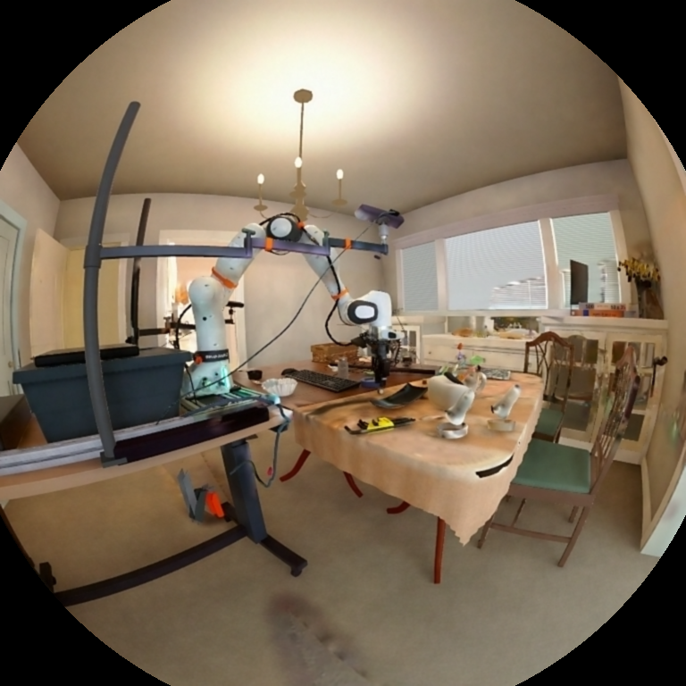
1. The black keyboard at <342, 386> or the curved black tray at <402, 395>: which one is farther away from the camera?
black keyboard
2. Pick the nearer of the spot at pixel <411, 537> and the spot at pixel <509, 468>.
spot at pixel <509, 468>
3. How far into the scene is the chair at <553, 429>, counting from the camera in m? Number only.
1.110
